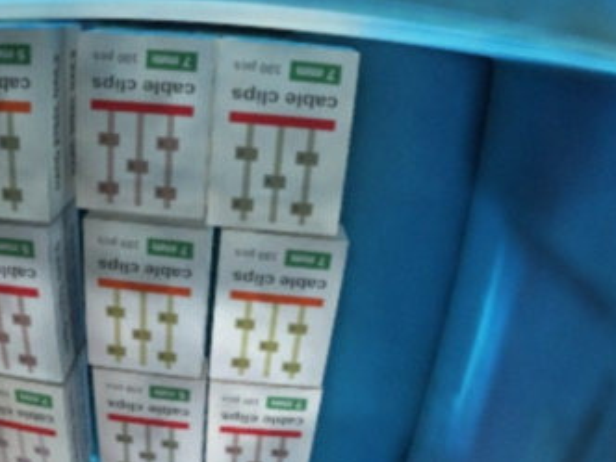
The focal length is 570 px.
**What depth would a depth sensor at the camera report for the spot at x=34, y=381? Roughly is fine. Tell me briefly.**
About 29 centimeters from the camera.

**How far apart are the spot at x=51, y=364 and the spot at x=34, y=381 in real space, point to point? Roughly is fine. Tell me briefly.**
About 2 centimeters.

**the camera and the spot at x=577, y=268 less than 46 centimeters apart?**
Yep

